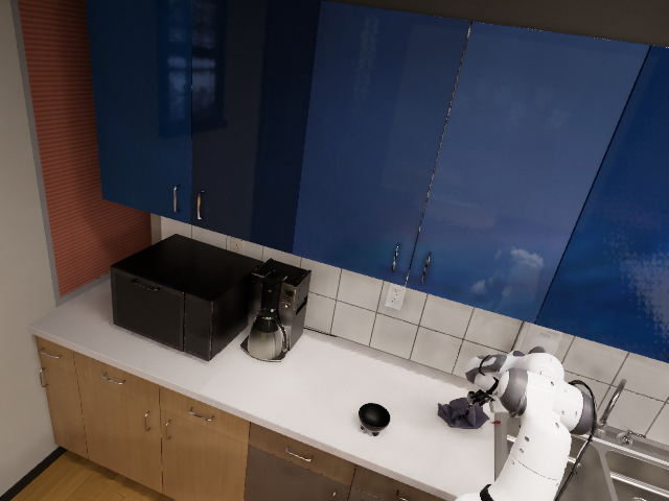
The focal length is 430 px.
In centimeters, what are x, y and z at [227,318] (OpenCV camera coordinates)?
(-45.9, 29.3, 184.6)

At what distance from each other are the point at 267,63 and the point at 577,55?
888mm

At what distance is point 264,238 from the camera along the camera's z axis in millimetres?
1621

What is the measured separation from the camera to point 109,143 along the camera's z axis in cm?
169.5

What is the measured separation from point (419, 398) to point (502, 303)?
647 millimetres

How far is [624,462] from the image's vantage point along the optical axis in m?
1.735

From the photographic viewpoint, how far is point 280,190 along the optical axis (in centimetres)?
152.6

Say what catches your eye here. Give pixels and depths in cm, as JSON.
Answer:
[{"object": "cupboard door", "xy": [160, 127], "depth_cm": 159.2}, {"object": "cabinet door", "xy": [136, 447], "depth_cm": 199.7}, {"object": "black microwave", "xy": [192, 303], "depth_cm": 171.3}, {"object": "dark cloth", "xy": [455, 408], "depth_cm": 173.0}]

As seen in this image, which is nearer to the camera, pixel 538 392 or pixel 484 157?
pixel 538 392

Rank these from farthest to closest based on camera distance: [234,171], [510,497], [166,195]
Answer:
[166,195] → [234,171] → [510,497]

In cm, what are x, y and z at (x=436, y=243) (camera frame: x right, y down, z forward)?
(33.4, -2.2, 141.1)

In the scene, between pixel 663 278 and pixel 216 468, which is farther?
pixel 216 468

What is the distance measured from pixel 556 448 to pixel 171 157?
59.36 inches

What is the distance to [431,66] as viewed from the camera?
1.227 meters

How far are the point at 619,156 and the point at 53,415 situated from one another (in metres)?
2.592

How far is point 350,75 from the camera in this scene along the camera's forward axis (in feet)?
4.282

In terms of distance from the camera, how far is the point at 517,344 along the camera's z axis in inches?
71.31

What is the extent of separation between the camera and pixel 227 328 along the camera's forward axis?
1873mm
